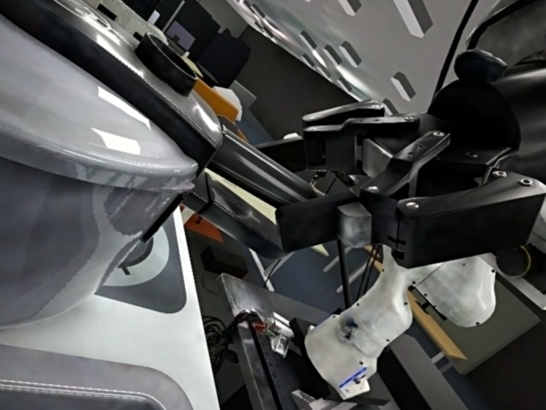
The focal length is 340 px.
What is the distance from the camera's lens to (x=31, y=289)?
0.113 m

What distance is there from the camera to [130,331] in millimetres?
169

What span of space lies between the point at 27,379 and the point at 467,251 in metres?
0.175

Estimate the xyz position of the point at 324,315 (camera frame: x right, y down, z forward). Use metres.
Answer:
(0.189, 0.403, 1.236)

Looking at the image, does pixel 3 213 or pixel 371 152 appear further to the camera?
pixel 371 152

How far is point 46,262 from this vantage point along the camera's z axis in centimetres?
10.8

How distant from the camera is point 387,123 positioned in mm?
196

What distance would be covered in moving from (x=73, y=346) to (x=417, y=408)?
1.214m

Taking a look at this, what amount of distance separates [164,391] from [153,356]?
0.019 meters

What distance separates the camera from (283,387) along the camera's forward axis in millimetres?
731

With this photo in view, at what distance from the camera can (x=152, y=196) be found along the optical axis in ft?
0.383

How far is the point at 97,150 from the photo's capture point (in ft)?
0.291

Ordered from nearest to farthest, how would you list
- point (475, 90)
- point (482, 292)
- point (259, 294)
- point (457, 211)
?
1. point (457, 211)
2. point (475, 90)
3. point (482, 292)
4. point (259, 294)

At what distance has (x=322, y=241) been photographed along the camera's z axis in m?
0.157

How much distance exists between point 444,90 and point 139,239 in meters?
0.186

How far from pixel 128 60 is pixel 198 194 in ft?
0.201

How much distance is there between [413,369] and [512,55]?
124.0cm

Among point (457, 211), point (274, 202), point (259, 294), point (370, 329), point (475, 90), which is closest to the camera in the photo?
point (457, 211)

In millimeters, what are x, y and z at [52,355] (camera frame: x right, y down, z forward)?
(-87, 59, 132)

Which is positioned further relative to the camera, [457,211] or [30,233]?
[457,211]

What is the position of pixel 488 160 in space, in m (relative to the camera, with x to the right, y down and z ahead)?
(0.101, -0.021, 0.159)

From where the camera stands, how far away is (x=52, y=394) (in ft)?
0.406

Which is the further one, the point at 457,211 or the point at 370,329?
the point at 370,329
